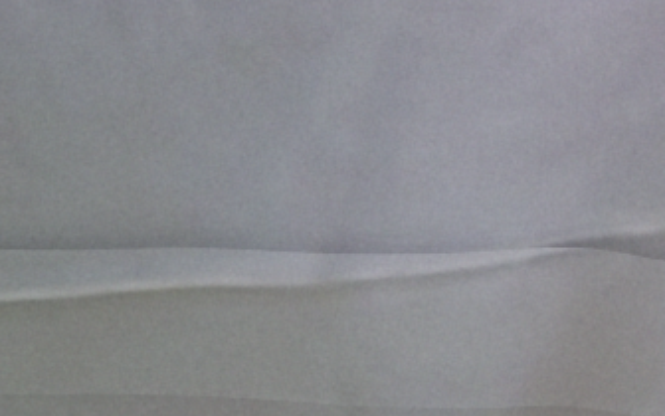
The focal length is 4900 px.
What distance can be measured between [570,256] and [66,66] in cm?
16.2

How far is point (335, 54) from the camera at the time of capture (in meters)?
1.330

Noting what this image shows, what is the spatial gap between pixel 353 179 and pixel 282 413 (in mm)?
96

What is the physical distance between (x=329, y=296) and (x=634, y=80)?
11.4 cm

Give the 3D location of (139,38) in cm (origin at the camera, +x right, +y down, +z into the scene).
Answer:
(-5.2, -4.6, 132.0)

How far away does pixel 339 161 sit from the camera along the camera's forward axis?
1.359 m

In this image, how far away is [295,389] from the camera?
4.651 ft

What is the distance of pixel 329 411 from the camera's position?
1.427 m

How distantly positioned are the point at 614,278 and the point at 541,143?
0.181 feet

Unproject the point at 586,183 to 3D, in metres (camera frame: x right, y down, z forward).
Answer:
(0.071, -0.007, 1.373)

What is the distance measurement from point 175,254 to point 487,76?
4.21 inches

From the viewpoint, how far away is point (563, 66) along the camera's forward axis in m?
1.339

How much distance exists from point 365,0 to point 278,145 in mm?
59

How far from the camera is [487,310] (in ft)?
4.597

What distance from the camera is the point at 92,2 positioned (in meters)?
1.309

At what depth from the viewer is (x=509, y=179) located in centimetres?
136.9

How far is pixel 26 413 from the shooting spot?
1.426 m

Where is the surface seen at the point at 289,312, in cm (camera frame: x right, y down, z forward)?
(-1.2, 3.0, 139.8)
